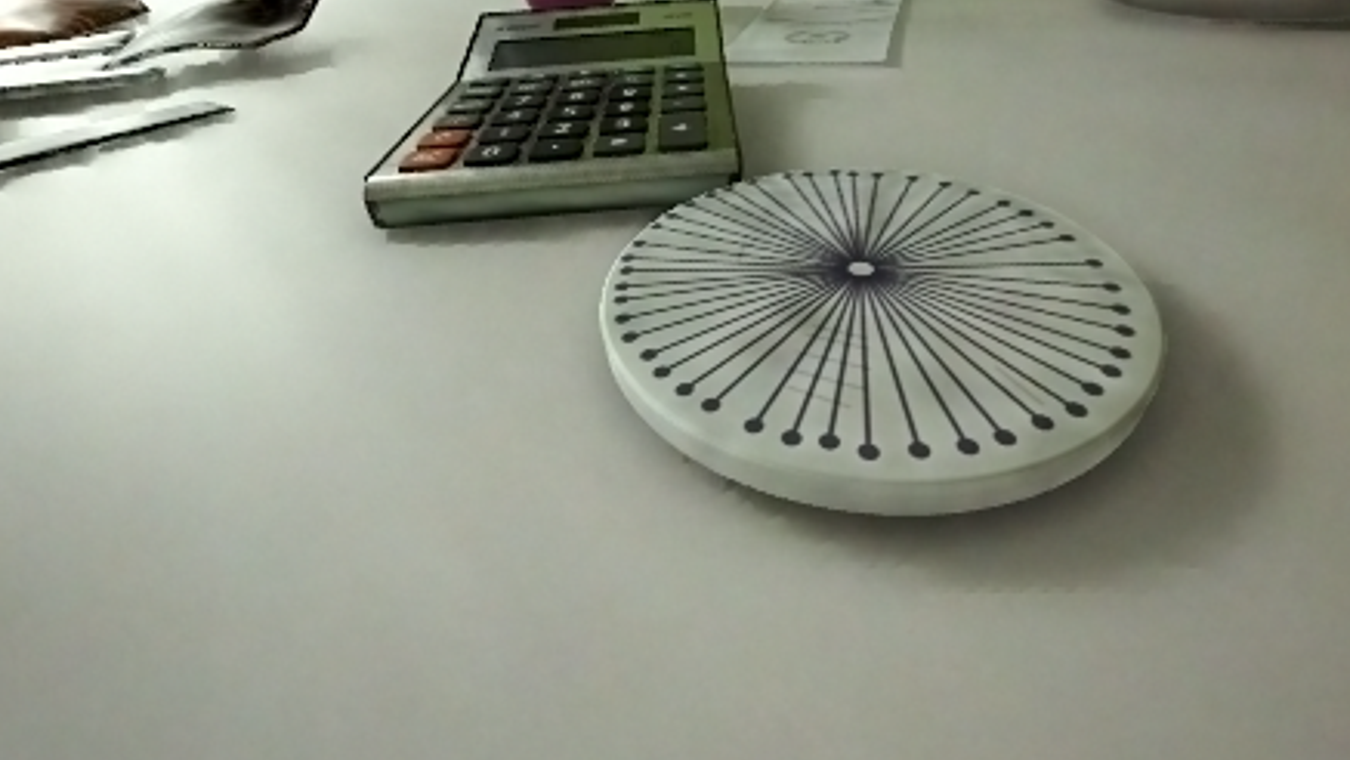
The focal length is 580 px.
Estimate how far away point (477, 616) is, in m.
0.073
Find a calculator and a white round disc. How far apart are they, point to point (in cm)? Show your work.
Calculator: at (505, 137), depth ≈ 17.0 cm
White round disc: at (987, 304), depth ≈ 10.3 cm
Gap across the image ≈ 12.4 cm
Depth gap = 17.0 − 10.3 = 6.7 cm
Total distance = √(gap across the image² + depth gap²) = √(12.4² + 6.7²) = 14.1 cm
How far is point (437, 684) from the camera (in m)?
0.067
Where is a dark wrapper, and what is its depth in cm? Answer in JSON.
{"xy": [248, 10], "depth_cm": 35.2}
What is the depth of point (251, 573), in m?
0.080
